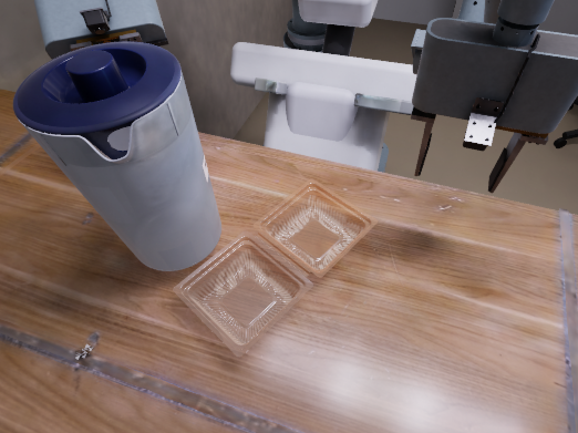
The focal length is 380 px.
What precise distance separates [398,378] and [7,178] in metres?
0.784

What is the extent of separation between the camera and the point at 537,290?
523 millimetres

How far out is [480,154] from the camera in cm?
194.8

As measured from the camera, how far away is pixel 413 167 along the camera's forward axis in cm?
191.9

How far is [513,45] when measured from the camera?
13.59 inches

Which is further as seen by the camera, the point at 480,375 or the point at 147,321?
the point at 147,321

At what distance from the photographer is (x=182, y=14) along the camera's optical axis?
1.518 m

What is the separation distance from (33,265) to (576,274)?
2.746ft

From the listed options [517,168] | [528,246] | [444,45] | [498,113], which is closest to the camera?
[444,45]

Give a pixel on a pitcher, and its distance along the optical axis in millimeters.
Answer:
[154, 187], 414 millimeters

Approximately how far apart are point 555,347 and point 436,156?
1625 millimetres

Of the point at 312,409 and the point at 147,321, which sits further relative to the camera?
the point at 147,321

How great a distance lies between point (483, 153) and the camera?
195.2 centimetres

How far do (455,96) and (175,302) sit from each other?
45.6 cm

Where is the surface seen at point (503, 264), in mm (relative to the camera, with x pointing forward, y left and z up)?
(555, -328, -73)

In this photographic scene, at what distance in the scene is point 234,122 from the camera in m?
2.090

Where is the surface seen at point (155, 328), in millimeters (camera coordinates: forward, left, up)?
(533, 186, -158)

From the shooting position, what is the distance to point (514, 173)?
6.059 feet
